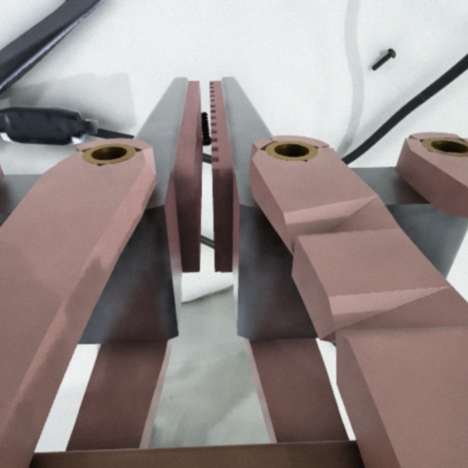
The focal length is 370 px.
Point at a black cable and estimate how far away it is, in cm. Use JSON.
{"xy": [38, 126], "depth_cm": 14.4}
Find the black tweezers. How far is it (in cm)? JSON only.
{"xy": [21, 54], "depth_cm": 13.4}
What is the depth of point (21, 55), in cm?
13.4
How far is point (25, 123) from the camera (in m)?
0.143
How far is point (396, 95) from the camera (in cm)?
15.2
